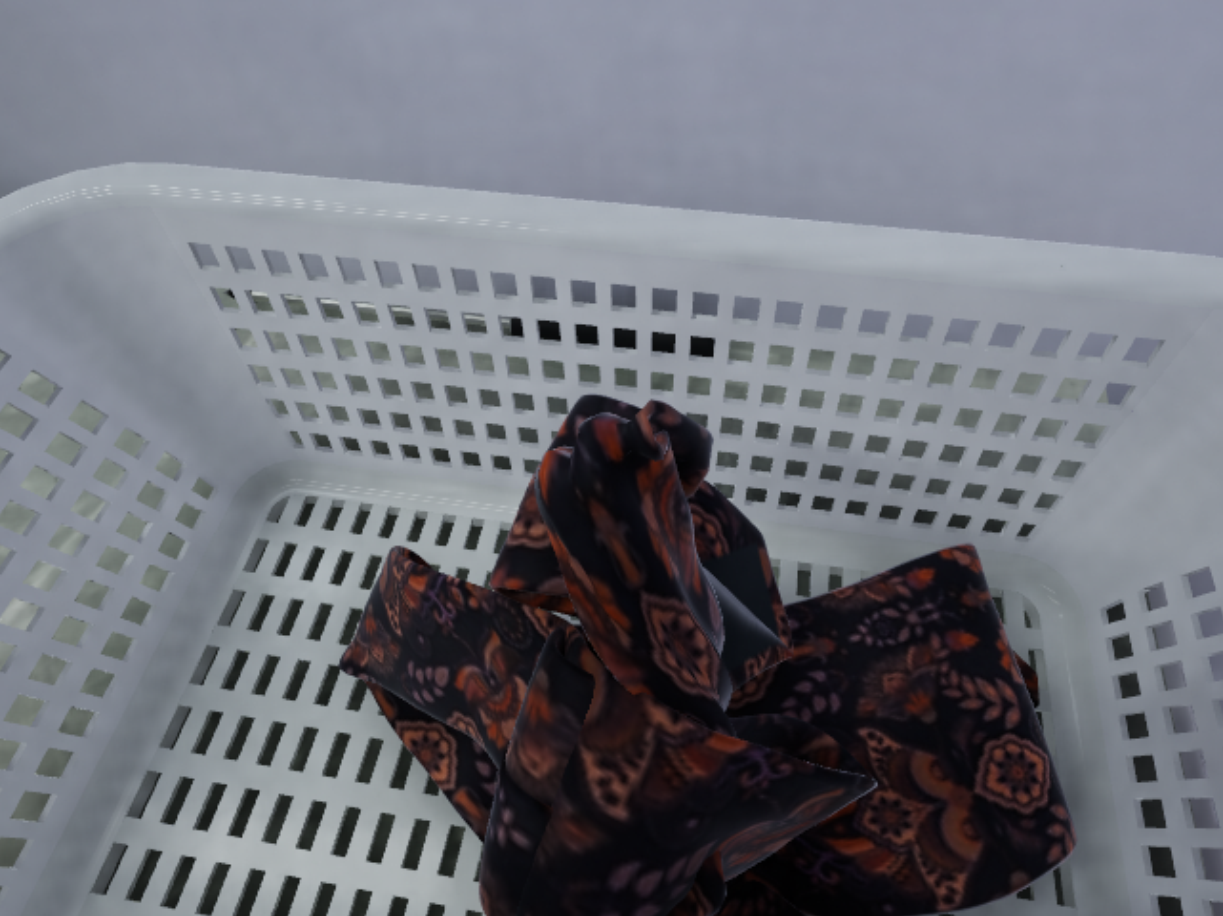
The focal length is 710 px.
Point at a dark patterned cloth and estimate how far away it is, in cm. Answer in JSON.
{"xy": [710, 766], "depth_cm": 10.0}
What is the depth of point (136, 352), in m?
0.207
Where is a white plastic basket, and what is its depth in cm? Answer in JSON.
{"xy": [94, 298], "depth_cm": 19.5}
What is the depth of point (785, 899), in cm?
16.3
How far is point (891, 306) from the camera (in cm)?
17.2
